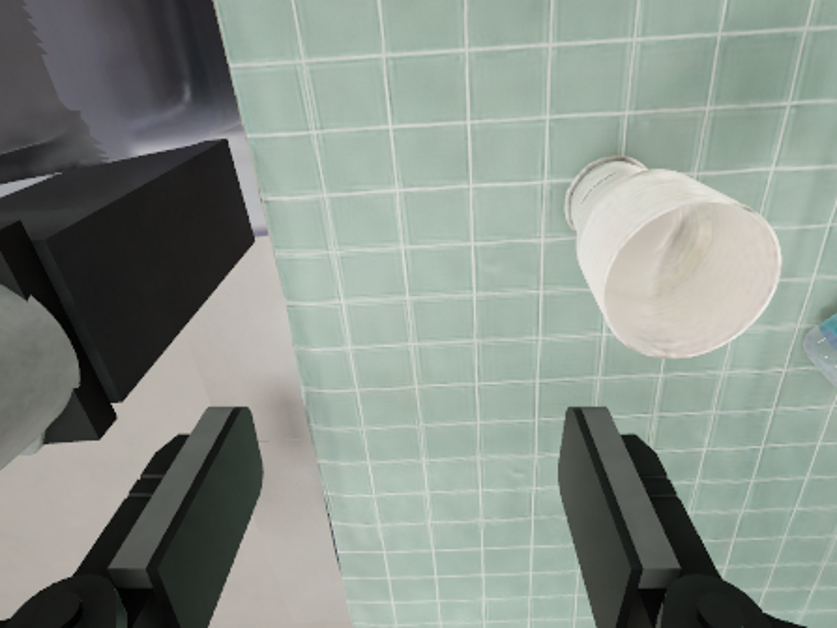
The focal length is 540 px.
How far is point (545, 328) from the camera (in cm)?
40.0
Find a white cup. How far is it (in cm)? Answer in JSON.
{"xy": [663, 284], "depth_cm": 30.7}
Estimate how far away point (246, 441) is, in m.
0.10
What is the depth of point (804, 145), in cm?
33.5
